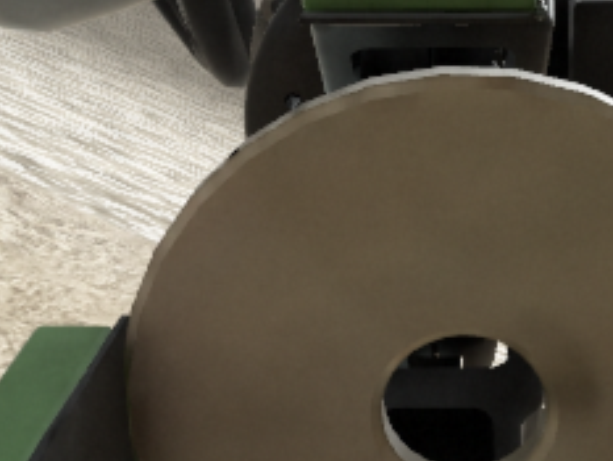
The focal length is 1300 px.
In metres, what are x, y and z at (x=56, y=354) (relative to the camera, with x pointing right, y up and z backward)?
(-0.021, -0.010, -0.112)

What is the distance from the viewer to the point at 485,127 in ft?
0.351

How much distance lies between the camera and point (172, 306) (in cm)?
11.5

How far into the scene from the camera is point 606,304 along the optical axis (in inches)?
4.37

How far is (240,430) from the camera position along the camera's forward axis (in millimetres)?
119

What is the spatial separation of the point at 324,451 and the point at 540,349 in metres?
0.022

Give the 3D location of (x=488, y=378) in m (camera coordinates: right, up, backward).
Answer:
(0.028, -0.023, -0.202)

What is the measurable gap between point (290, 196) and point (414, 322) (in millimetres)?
16

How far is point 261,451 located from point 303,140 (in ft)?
0.097

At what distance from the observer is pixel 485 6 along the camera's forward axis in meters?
0.125

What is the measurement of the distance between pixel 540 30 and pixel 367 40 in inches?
0.98

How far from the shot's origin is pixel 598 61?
231 mm

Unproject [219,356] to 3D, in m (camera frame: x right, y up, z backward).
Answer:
(-0.008, -0.011, -0.116)

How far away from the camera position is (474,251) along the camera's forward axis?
111 millimetres

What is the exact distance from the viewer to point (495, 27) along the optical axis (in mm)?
181

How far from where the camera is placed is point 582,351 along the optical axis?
0.369 feet
